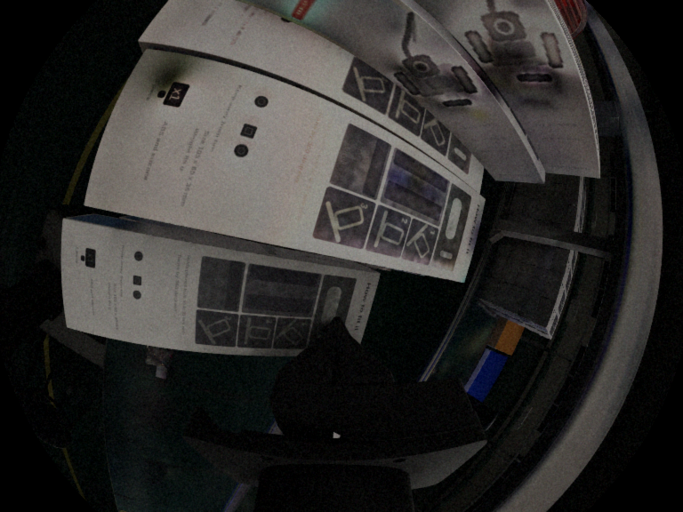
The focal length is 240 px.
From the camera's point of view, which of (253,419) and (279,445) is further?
(253,419)

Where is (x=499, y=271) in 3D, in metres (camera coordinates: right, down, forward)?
(0.412, 0.041, 0.545)

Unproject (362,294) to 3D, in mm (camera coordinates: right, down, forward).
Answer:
(14, 26, 164)

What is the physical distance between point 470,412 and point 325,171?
10.2 centimetres

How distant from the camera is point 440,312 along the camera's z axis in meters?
0.50

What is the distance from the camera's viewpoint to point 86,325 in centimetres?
8.0

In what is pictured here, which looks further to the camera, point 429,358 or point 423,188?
point 429,358

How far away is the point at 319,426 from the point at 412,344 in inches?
17.96

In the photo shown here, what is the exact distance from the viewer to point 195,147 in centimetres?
6.7

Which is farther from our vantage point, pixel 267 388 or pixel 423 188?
pixel 267 388

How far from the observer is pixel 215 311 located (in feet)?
0.39

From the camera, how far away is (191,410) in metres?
0.27

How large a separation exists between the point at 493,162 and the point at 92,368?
1.50 meters

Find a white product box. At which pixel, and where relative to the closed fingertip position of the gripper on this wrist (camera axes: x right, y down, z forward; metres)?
(220, 276), offset (-0.061, -0.034, -0.040)

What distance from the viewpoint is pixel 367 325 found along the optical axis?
40.2 cm

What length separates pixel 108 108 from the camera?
0.52m

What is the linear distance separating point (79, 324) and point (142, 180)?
0.11m

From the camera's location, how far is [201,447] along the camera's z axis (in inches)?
2.18
